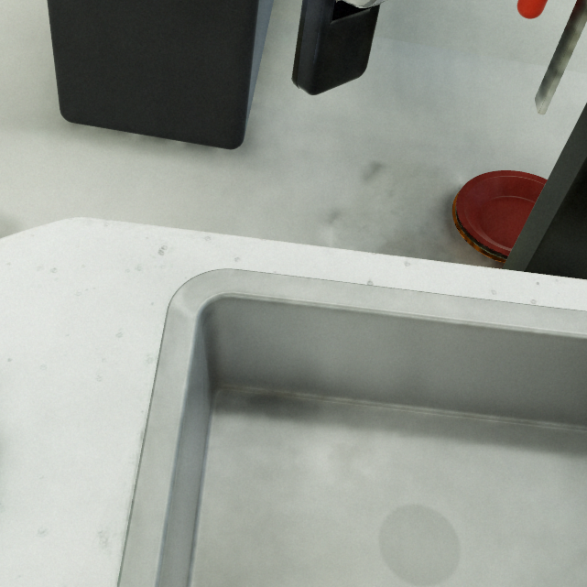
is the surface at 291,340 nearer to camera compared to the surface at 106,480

no

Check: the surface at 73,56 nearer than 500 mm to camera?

no

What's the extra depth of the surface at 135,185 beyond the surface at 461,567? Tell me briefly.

I'd say 793 mm.

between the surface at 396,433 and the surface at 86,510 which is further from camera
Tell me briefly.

Farther: the surface at 396,433

